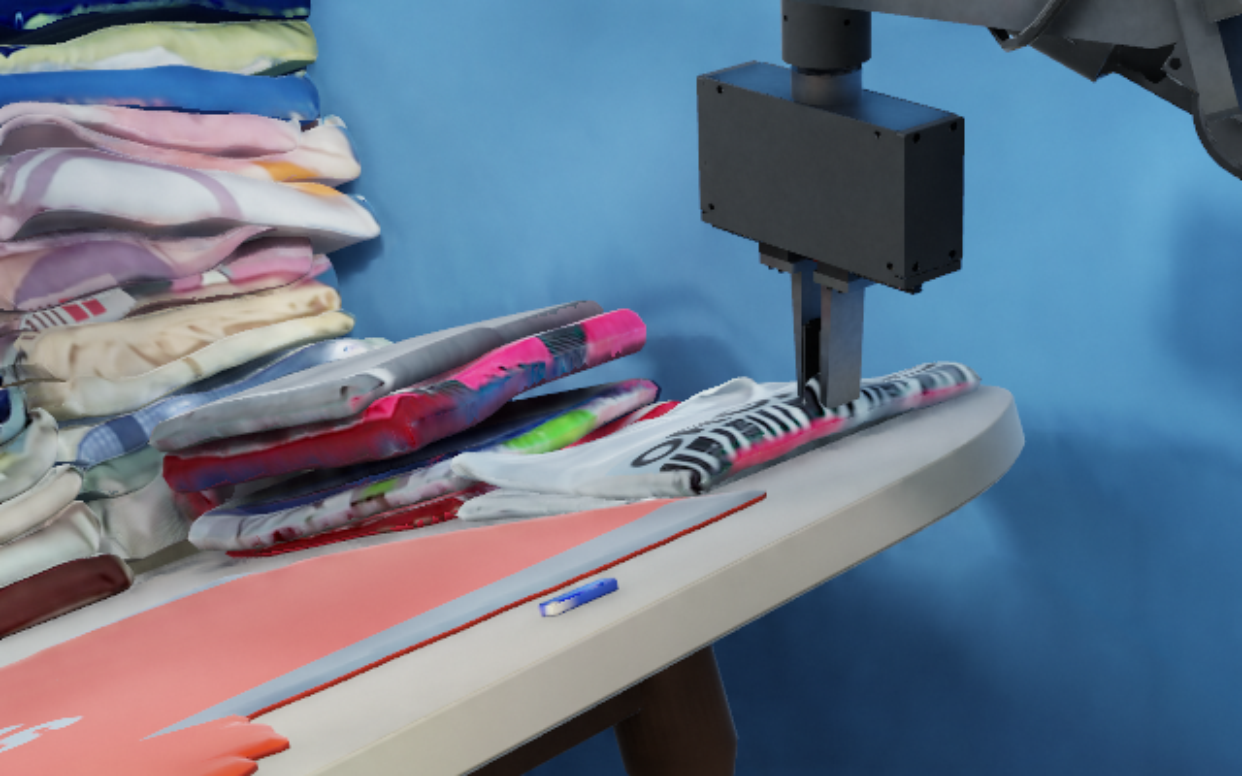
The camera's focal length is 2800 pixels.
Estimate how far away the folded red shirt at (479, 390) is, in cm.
179.6
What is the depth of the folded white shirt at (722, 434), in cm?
160.4
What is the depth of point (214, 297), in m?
1.919
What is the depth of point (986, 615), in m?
1.789
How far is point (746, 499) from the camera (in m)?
1.358
